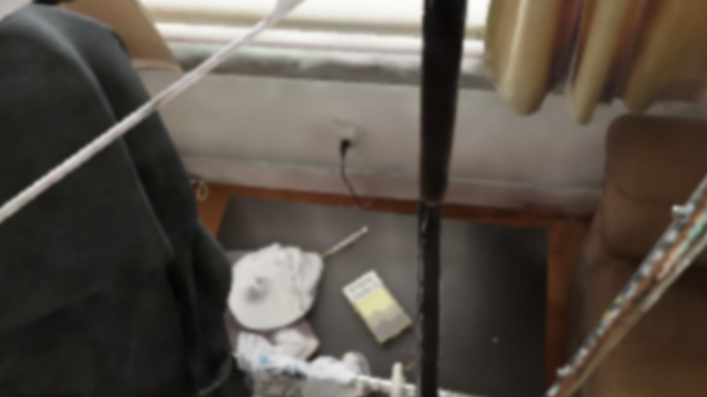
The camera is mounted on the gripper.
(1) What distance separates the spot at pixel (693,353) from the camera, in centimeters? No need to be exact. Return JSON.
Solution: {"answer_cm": 117}
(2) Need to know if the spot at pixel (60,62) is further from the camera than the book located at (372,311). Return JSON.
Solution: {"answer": false}
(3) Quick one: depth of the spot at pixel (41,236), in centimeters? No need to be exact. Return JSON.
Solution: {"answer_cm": 54}
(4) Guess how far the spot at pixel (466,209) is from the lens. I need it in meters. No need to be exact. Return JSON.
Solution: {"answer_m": 2.01}
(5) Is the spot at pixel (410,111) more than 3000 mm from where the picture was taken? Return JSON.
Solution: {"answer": false}
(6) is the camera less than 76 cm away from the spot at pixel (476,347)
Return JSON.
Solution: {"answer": false}
